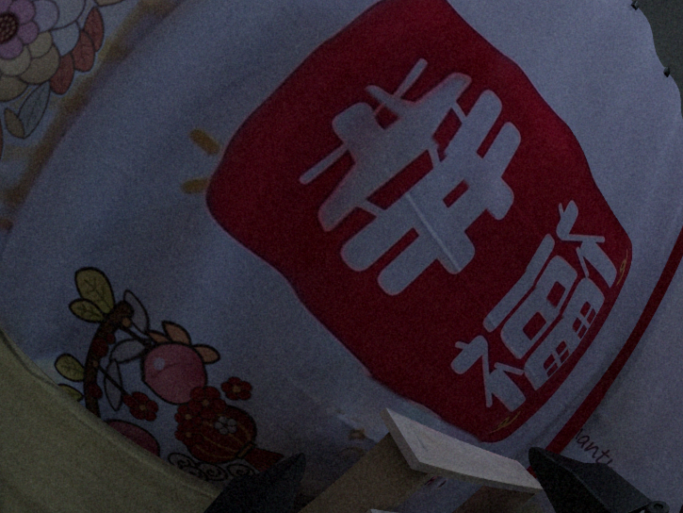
Which has the larger depth value, point x=489, y=458 or point x=538, y=471? Answer in a sentence. Point x=489, y=458 sits farther back.
Give me the range from the camera to point x=666, y=0. [mm] Tell me briefly. Somewhere near 575 mm.
What's the depth of point x=677, y=19 in this frame, in mm? Answer in a sentence. That's 594 mm.
How far is point x=471, y=473 from me, looking through this camera, in mm? Answer in a sentence. The depth is 244 mm.
Which is more close to camera, point x=383, y=453 or point x=540, y=479? Tell me briefly. Going with point x=540, y=479.
How far from point x=489, y=458 is point x=538, y=471, in mm? Answer in a sentence. The distance is about 298 mm.
